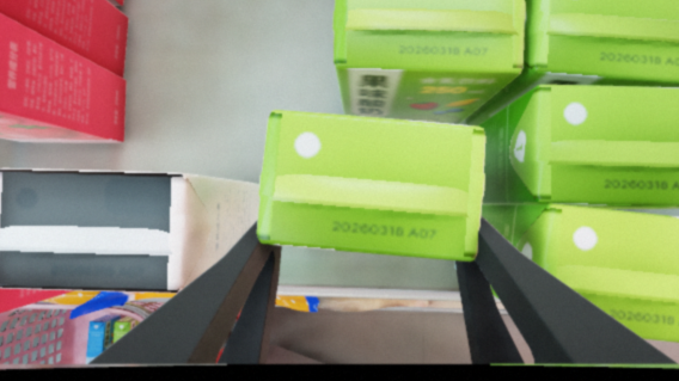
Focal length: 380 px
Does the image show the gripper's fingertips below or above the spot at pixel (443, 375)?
above
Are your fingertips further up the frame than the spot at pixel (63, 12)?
no
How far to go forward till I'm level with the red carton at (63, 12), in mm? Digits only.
102
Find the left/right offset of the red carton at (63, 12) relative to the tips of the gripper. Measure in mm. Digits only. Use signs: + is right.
-146
